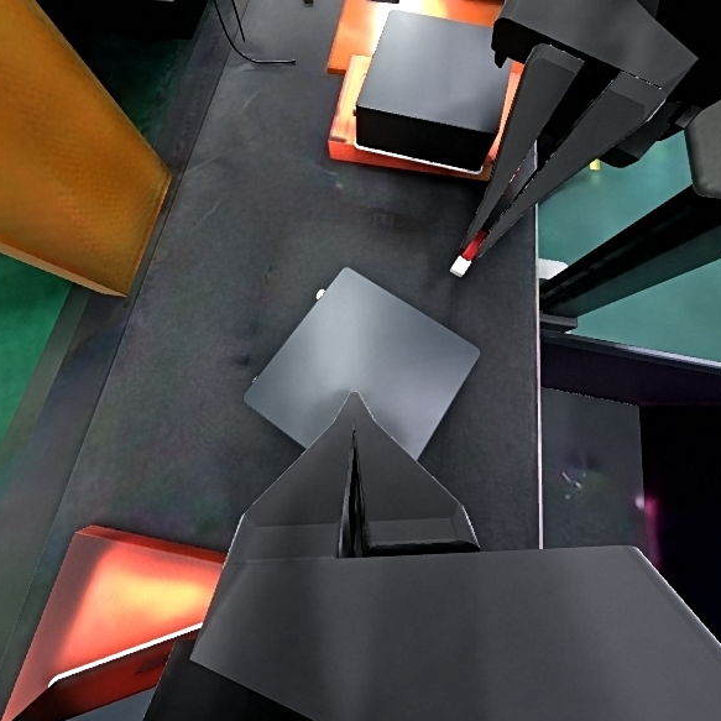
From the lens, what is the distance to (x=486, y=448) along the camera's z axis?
0.515 feet

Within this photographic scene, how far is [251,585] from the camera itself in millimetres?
36

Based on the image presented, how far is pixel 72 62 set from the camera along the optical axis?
0.129m

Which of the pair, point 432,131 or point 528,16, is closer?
point 528,16

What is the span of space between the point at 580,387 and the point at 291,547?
662 millimetres

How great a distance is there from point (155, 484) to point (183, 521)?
0.031m

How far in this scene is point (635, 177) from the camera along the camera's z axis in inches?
45.29

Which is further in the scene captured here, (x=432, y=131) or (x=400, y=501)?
(x=432, y=131)

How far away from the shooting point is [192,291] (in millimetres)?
178

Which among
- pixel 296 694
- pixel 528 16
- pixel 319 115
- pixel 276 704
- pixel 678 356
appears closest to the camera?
pixel 296 694

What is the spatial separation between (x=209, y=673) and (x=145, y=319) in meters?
0.203

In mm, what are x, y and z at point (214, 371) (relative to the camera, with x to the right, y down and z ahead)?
(-105, 7, 167)

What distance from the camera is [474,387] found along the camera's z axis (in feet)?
0.540

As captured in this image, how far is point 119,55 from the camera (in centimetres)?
25.2

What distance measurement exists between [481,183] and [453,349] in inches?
6.58

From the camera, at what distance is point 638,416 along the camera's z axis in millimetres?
531

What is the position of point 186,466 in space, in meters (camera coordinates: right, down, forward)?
(-0.115, 0.070, 0.155)
